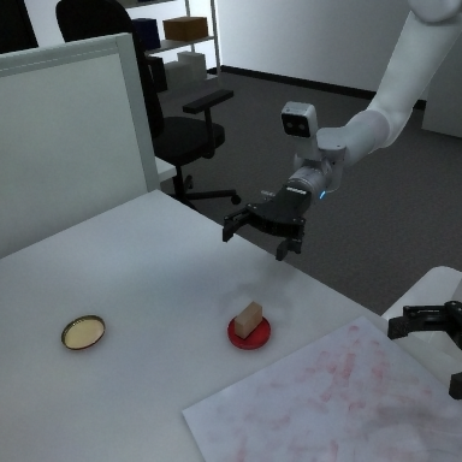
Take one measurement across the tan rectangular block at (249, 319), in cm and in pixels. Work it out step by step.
Real span: about 5.6 cm
Edge pixels: (234, 334), (262, 307)
Apparent span = sqrt((262 - 234)^2 + (334 - 307)^2) = 39 px
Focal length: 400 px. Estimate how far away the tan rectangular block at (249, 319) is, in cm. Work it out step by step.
Depth = focal length * real span / apparent span = 400 * 5.6 / 39 = 57.4 cm
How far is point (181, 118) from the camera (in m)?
2.20
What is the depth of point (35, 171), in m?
0.79
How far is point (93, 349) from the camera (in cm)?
59.9
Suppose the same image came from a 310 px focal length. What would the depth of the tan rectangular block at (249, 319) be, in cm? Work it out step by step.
Depth = focal length * real span / apparent span = 310 * 5.6 / 39 = 44.5 cm
